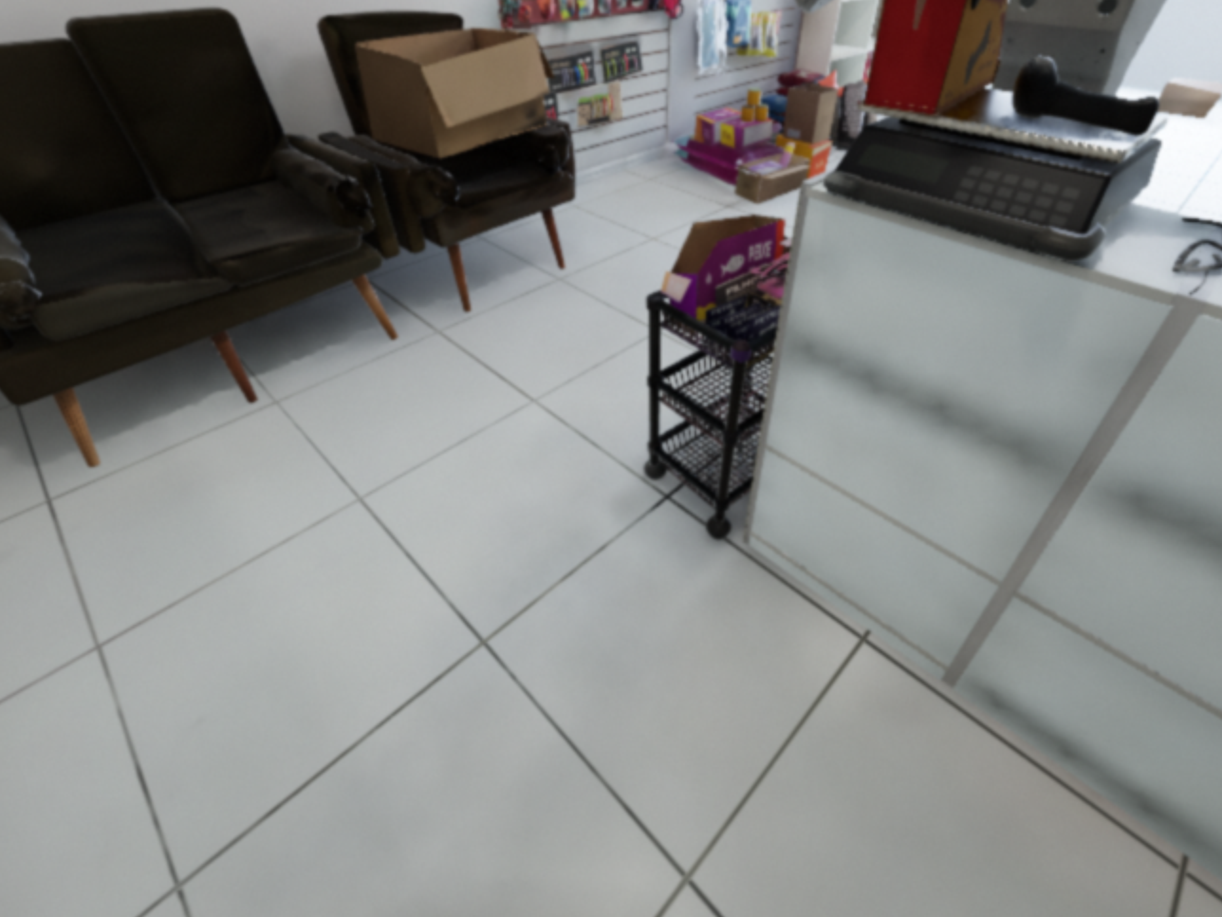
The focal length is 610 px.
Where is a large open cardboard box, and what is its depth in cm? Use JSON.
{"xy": [424, 78], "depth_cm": 184.4}
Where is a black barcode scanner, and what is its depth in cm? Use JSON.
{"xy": [1031, 93], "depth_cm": 78.5}
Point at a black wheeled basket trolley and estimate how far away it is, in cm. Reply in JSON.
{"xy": [735, 411], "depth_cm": 124.4}
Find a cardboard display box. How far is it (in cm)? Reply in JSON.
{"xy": [925, 29], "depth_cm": 78.1}
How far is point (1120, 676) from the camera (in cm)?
93.7
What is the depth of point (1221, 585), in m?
0.780
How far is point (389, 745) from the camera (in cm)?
112.0
